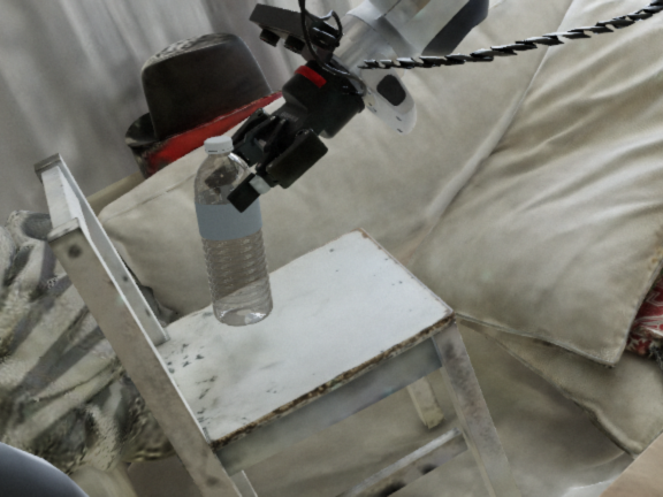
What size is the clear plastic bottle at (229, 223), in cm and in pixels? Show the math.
Real span ~ 18.1 cm
Opposite edges: (218, 154), (247, 325)
Span in the image = sqrt((247 - 218)**2 + (325 - 154)**2) = 173 px
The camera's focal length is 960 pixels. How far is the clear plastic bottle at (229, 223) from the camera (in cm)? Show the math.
Depth = focal length * real span / span in the image = 960 * 18.1 / 173 = 100.4 cm
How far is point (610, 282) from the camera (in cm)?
111.8
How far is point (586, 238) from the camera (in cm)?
115.4
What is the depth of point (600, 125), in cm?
126.8
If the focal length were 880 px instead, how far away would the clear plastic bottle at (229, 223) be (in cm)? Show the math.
Depth = focal length * real span / span in the image = 880 * 18.1 / 173 = 92.1 cm
